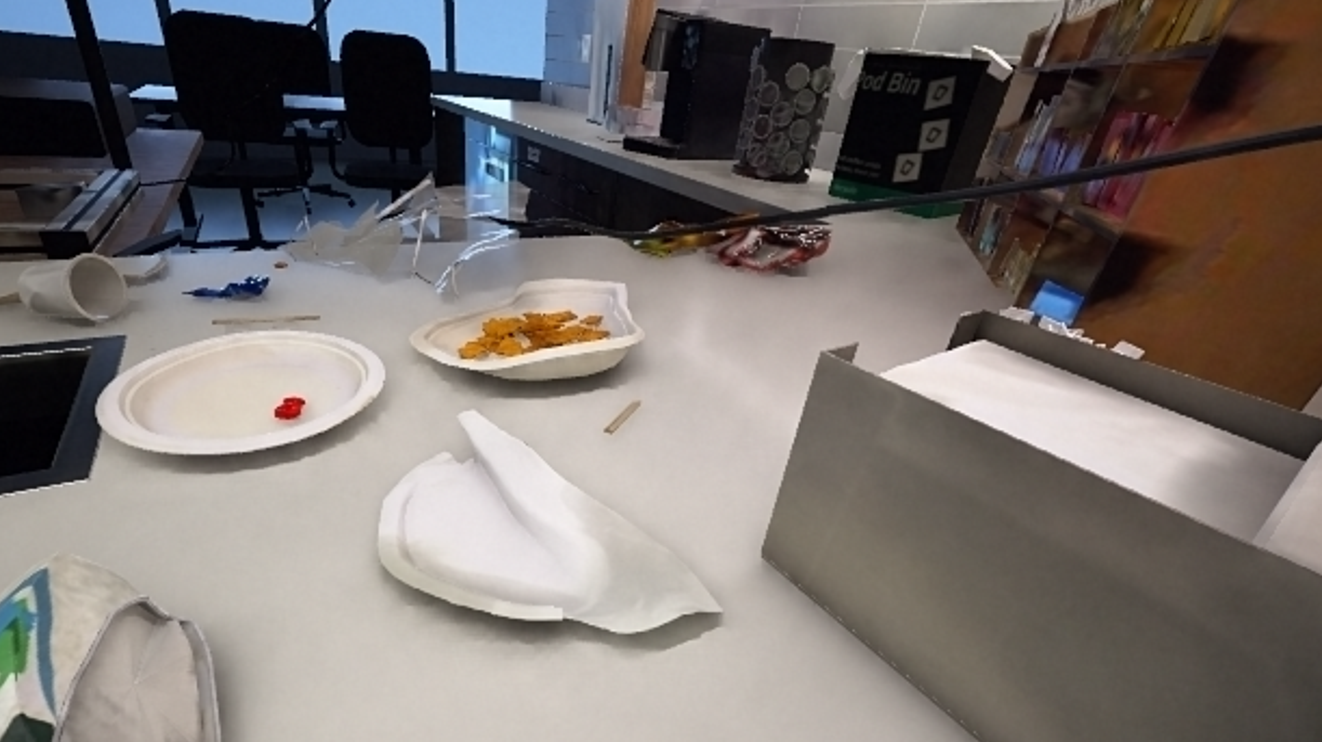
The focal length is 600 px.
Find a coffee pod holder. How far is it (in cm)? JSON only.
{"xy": [775, 141], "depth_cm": 138.5}
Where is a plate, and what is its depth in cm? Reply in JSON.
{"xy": [221, 399], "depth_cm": 37.1}
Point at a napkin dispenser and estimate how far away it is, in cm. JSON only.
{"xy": [1013, 563], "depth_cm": 19.6}
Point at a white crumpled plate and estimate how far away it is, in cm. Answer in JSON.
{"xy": [587, 570], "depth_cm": 26.8}
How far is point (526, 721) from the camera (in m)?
0.21
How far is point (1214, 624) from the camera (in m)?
0.16
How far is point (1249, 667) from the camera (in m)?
0.15
